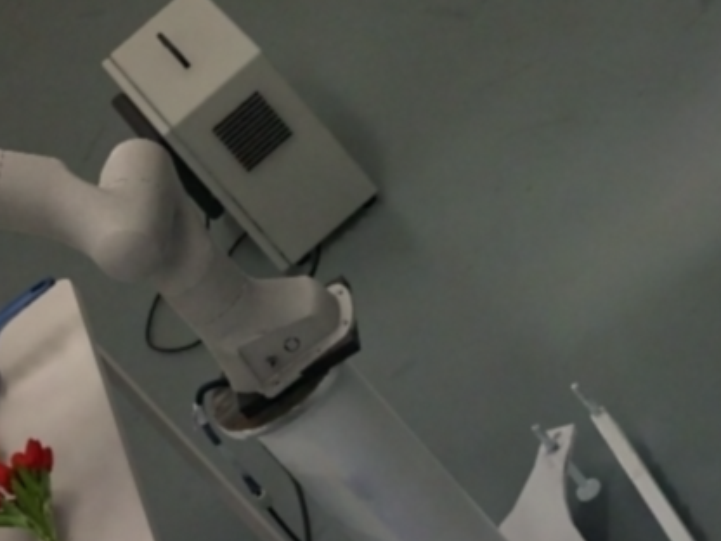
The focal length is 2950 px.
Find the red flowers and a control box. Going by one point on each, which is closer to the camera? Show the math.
Red flowers: at (33, 510), depth ≈ 436.7 cm
Control box: at (288, 181), depth ≈ 595.4 cm
Depths: 436.7 < 595.4
Closer to the camera: red flowers
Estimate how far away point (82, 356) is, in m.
4.74
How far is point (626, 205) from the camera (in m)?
5.55
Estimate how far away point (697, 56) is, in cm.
576.6
